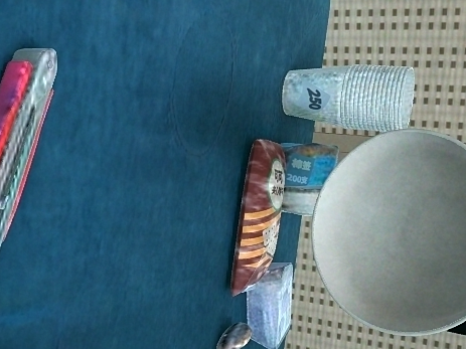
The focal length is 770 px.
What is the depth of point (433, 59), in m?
1.26
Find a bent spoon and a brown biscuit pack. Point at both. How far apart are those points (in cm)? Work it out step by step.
Bent spoon: pixel (227, 346), depth ~ 82.1 cm
Brown biscuit pack: pixel (247, 251), depth ~ 82.1 cm
Offset in the image plane ~ 10.3 cm
Depth offset = 82.1 - 82.1 = 0.0 cm
Straight-line distance = sqrt(offset in the image plane**2 + depth offset**2) = sqrt(10.3**2 + 0.0**2) = 10.3 cm
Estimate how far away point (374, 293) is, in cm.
50.0
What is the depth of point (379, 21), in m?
1.27
